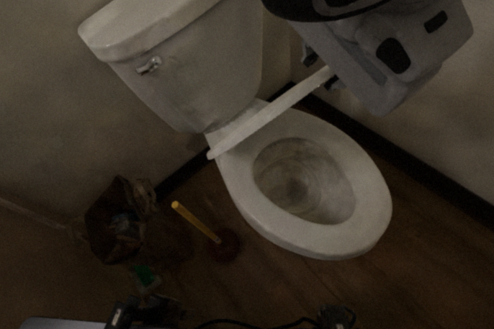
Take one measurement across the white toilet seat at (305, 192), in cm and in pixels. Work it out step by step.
True size ≈ 33.4 cm
Edge pixels: (259, 225), (365, 152)
Apparent size = √((365 − 259)² + (225 − 152)²) = 129 px
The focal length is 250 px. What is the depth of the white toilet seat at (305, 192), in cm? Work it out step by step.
Depth = focal length × true size / apparent size = 250 × 33.4 / 129 = 64.7 cm
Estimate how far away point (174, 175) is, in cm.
123.2
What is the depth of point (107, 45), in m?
0.53
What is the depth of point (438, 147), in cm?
82.1
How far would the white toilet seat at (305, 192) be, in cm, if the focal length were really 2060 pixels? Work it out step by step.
Depth = focal length × true size / apparent size = 2060 × 33.4 / 129 = 533.4 cm
